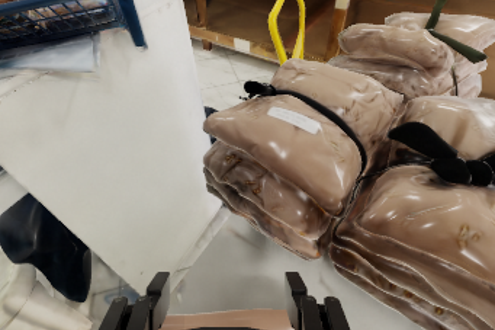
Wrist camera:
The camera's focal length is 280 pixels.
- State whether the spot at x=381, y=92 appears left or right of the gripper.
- right
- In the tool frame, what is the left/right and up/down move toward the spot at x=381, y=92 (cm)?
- right: 13.8 cm, up: 12.8 cm
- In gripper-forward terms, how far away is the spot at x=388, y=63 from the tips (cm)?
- around 18.0 cm
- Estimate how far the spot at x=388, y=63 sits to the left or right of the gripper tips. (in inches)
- right: 7.5 in
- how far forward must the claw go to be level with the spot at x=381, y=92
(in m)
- around 0.100 m
